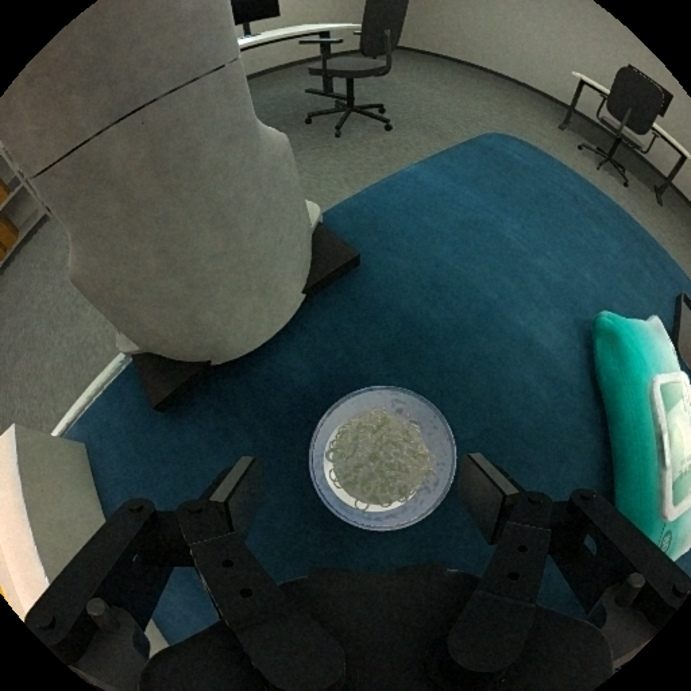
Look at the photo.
Query: Give me the range from the camera to point <159, 240>.
1: 256 millimetres
2: 94 millimetres
3: 57 millimetres
4: 155 millimetres
Result: 2
Query: What's the depth to point <92, 506>?
1: 126 millimetres
2: 87 millimetres
Result: 1
Query: what is the distance from camera to point <99, 193> minus the distance to point <235, 593>
1: 29 millimetres
2: 13 millimetres
Result: 1
Query: Give me the depth of point <201, 308>.
1: 64 millimetres
2: 275 millimetres
3: 133 millimetres
4: 569 millimetres
Result: 3
Query: Point <571, 228> vs point <230, 89>, which is nearer the lens?
1: point <571, 228>
2: point <230, 89>
Result: 2
Query: If I drew a straight line from point <159, 240> to point <99, 193>, how long would it be?
1: 7 millimetres
2: 33 millimetres
3: 3 millimetres
4: 15 millimetres
Result: 2
Query: Between point <571, 228> and point <230, 89>, how far is it?
1: 457 millimetres
2: 231 millimetres
3: 325 millimetres
Result: 3
